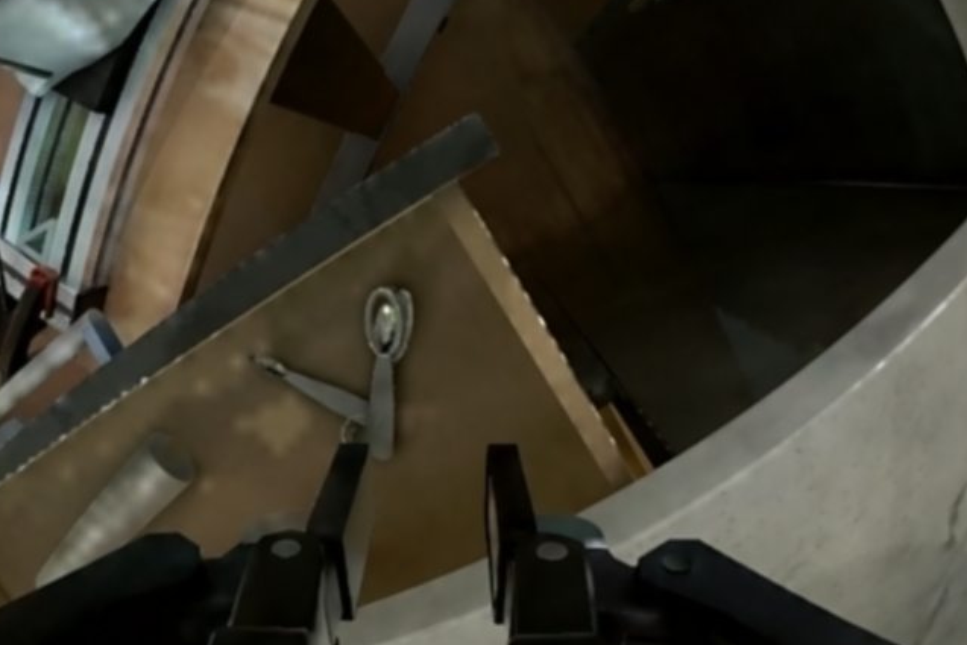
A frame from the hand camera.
In the end effector frame, what up/down move lines me up with the whitish cylinder at (100, 528), in mm?
Answer:
Down: 208mm.
How far is the fingertip position from the point at (421, 207), in mm?
Answer:
242mm.
What is the separation between the fingertips and the point at (47, 243), in mm?
Answer:
363mm.
